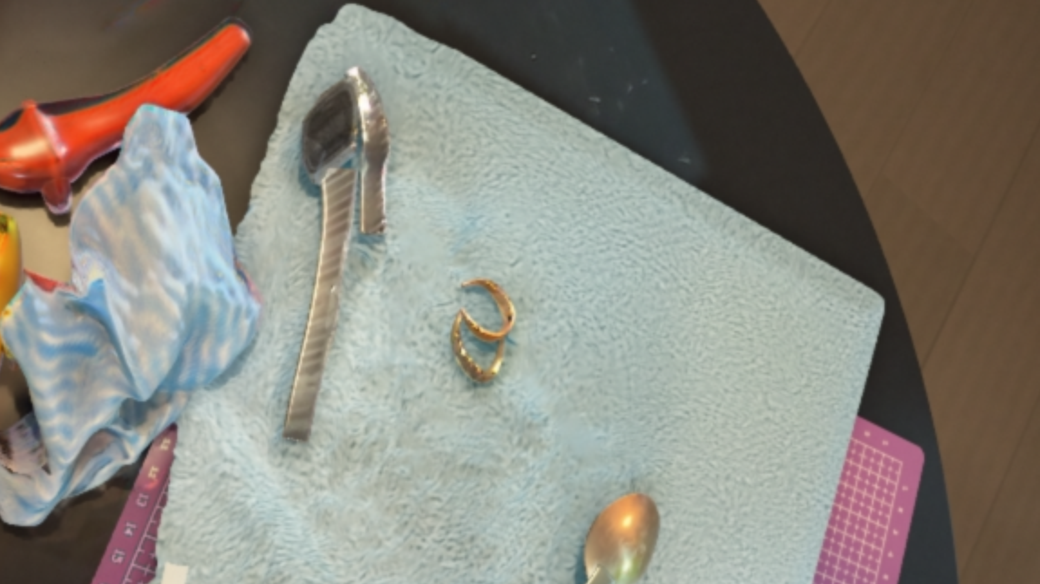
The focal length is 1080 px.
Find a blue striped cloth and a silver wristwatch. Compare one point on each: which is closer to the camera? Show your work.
Blue striped cloth: pixel (132, 266), depth ≈ 32.8 cm
Silver wristwatch: pixel (355, 102), depth ≈ 38.7 cm
Depths: 32.8 < 38.7
Closer to the camera: blue striped cloth
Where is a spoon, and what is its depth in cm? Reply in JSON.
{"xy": [628, 555], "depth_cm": 39.7}
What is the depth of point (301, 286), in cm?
37.8
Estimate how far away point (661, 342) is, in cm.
42.7
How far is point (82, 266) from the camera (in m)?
0.324
